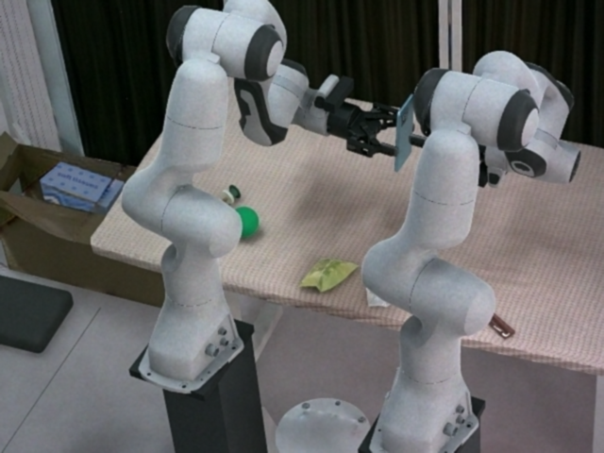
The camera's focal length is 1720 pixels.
Question: How far off is the light blue smartphone at <403, 135> from whoever took this picture?
Answer: 350 centimeters

Question: Depth of the yellow green packet at <335, 268> from the viewer?
Answer: 352 centimeters

Question: From the camera, how far is the point at <180, 137>?
Answer: 309 centimeters

